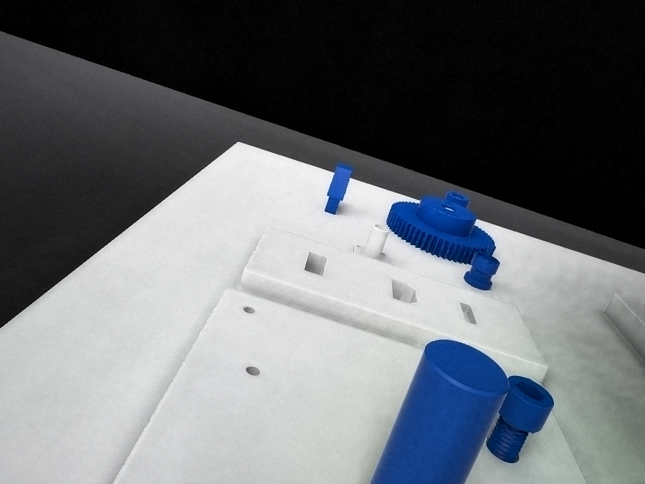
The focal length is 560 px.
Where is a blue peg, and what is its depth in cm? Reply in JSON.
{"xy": [448, 406], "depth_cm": 9.6}
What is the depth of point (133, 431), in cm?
12.8
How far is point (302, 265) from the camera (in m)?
0.220
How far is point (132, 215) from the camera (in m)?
0.250
